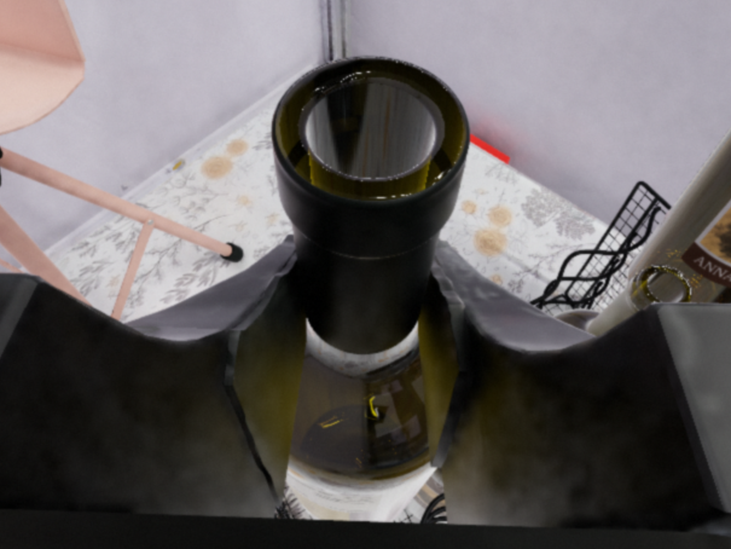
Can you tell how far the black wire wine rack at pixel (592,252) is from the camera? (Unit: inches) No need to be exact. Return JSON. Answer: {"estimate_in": 17}
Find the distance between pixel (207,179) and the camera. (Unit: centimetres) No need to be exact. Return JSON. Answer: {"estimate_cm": 70}
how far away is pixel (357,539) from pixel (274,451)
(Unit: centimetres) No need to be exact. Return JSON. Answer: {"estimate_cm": 9}
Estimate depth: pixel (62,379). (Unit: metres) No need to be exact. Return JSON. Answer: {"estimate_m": 0.04}
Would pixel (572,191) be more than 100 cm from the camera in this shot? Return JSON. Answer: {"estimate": false}
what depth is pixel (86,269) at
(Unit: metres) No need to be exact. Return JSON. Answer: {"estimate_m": 0.64}
